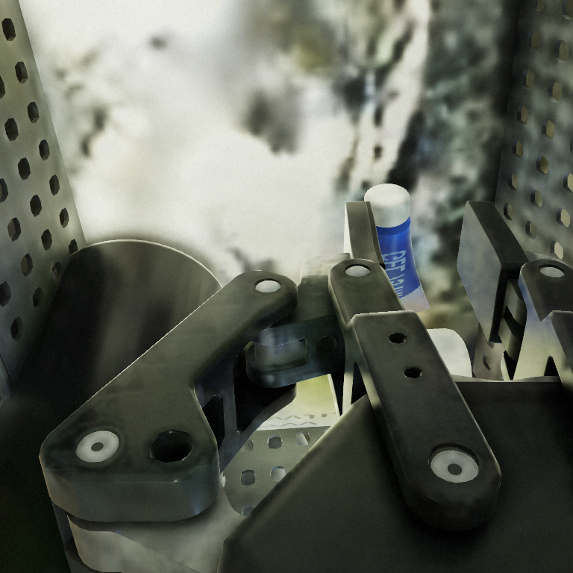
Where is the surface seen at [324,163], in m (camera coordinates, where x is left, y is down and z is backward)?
(-0.012, -0.037, -0.183)

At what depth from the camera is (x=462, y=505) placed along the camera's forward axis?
2.74 inches

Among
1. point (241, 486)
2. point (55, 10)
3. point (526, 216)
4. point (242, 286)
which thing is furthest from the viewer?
point (241, 486)

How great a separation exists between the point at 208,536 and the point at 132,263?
0.103m

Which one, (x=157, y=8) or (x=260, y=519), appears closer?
(x=260, y=519)

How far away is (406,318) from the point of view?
0.334ft

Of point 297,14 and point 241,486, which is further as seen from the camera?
point 241,486

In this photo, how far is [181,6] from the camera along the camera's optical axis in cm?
15.7

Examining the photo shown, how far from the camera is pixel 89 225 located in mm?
188

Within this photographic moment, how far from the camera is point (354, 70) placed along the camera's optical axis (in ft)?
0.554

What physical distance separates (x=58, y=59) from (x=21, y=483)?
0.105 m

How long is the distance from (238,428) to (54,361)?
0.054 m

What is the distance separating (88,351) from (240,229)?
0.065 metres

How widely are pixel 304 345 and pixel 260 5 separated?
91 millimetres

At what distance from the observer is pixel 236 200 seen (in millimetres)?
187

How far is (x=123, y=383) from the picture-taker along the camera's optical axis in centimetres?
9.5

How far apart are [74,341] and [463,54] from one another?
12.8cm

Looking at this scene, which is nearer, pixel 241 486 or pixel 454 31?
pixel 454 31

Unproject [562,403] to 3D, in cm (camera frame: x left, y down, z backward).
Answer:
(-4.3, 1.8, -9.4)

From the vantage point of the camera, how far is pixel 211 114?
17.2cm

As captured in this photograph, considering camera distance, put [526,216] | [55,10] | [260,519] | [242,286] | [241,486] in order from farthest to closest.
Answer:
[241,486]
[526,216]
[55,10]
[242,286]
[260,519]

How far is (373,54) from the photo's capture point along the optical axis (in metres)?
0.167

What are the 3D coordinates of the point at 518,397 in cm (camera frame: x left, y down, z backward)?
(-3.6, 1.7, -9.5)
